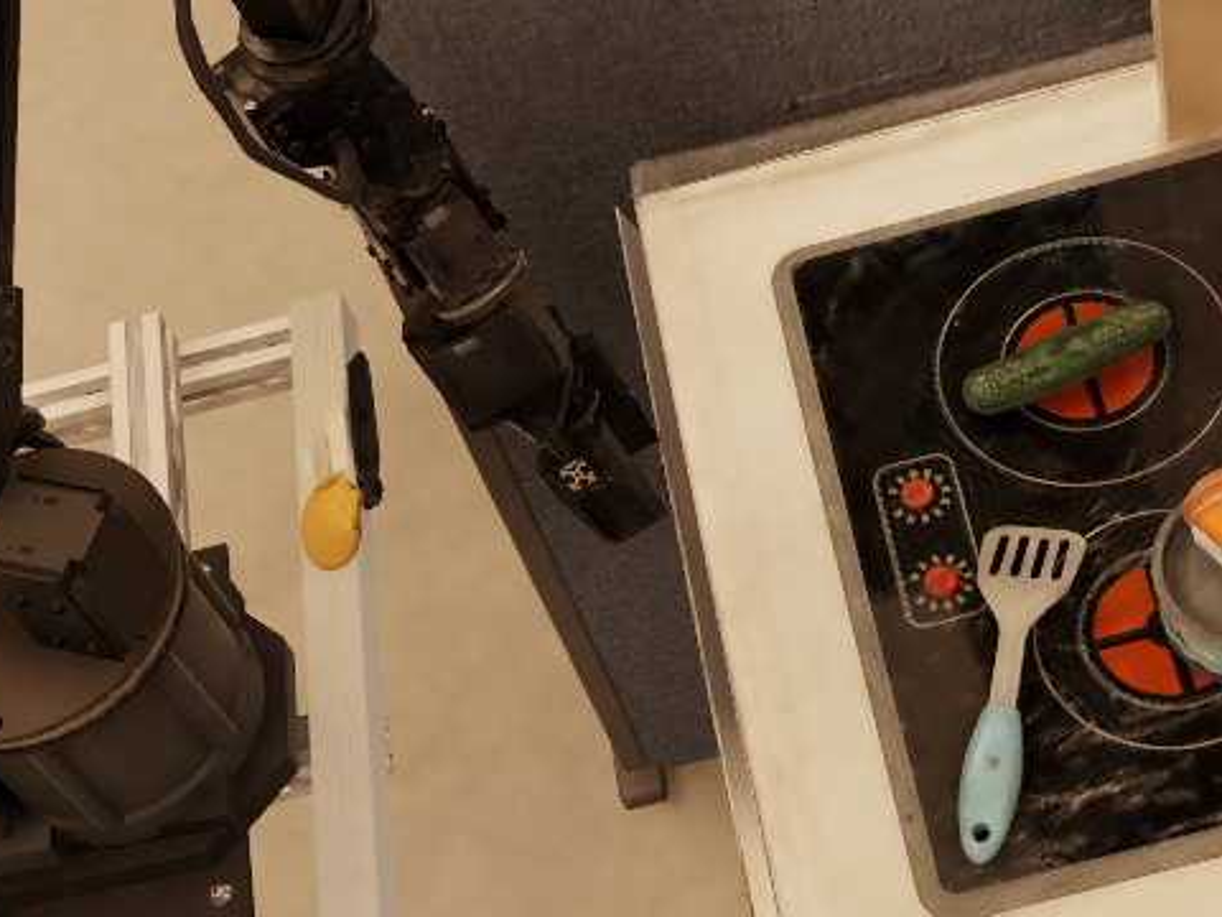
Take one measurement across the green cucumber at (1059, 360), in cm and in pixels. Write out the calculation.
Actual size ≈ 7.9 cm
Opposite edges: (967, 403), (1167, 311)
Apparent size = √((1167 − 967)² + (403 − 311)²) = 220 px
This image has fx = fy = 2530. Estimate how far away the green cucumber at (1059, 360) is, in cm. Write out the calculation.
Depth = focal length × actual size ÷ apparent size = 2530 × 7.9 ÷ 220 = 90.8 cm
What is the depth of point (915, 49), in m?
1.169
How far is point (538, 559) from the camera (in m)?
1.424
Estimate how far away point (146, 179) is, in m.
1.997
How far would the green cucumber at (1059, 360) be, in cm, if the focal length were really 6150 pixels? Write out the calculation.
Depth = focal length × actual size ÷ apparent size = 6150 × 7.9 ÷ 220 = 220.8 cm
